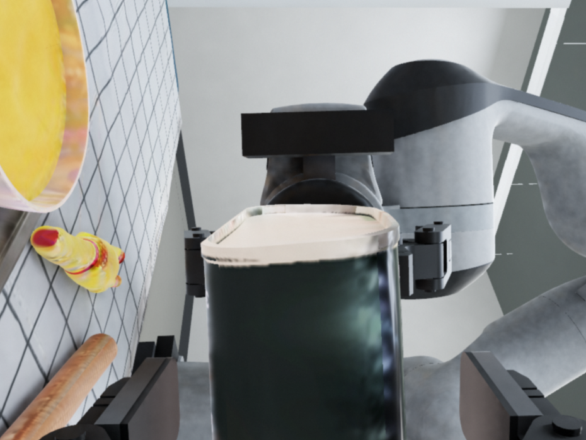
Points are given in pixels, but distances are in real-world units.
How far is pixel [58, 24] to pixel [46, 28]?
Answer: 11 mm
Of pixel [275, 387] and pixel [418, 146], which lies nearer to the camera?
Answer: Pixel [275, 387]
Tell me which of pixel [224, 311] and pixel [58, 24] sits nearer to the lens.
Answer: Pixel [224, 311]
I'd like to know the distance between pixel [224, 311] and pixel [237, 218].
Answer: 55 mm
